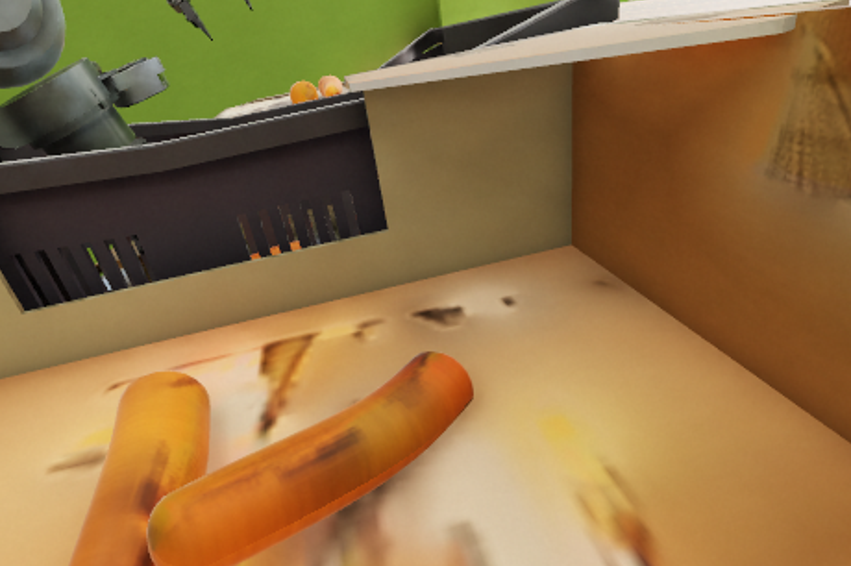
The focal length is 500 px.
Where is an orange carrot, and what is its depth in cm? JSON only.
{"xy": [426, 391], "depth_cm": 19.9}
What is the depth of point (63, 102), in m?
0.346
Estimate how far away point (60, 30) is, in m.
0.341
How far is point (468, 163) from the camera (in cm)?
29.9
